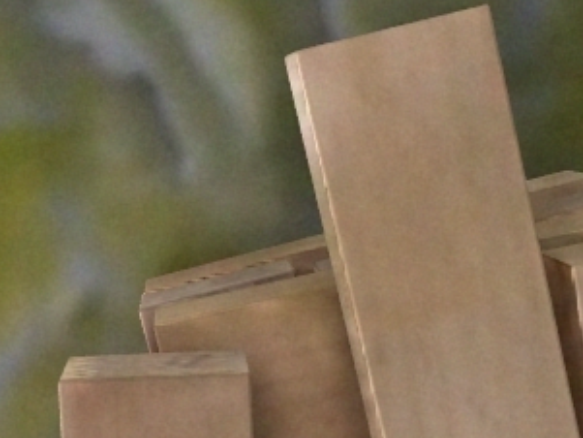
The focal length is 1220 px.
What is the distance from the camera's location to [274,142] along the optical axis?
20.9 centimetres

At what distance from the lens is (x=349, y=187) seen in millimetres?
150

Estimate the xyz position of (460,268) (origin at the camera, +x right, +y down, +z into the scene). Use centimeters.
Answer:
(2.1, 0.6, 15.2)

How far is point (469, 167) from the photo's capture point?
15.1 cm

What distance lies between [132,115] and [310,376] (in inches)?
2.48

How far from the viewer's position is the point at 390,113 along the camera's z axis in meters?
0.150

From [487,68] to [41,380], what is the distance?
100 millimetres

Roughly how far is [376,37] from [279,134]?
0.062 m

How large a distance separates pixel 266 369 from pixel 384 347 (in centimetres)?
2.1

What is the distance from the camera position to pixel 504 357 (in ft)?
0.505

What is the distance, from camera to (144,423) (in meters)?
0.150

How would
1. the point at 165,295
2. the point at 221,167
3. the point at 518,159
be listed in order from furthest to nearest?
the point at 221,167
the point at 165,295
the point at 518,159

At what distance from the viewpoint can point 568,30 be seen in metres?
0.212

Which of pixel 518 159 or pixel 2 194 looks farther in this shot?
pixel 2 194

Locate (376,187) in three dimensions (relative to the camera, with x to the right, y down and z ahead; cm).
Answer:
(1.0, -0.4, 15.0)

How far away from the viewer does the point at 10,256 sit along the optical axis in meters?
0.207

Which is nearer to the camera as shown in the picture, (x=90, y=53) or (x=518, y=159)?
(x=518, y=159)
